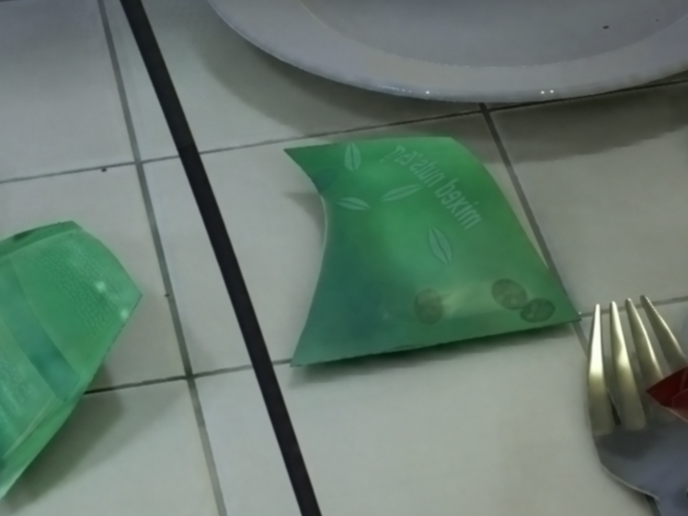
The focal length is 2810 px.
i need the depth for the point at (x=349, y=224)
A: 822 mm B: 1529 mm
A
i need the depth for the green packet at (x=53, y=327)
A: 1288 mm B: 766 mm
B
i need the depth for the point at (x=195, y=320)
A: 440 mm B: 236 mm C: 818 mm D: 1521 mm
C
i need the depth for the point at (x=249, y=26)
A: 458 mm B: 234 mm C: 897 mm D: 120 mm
C
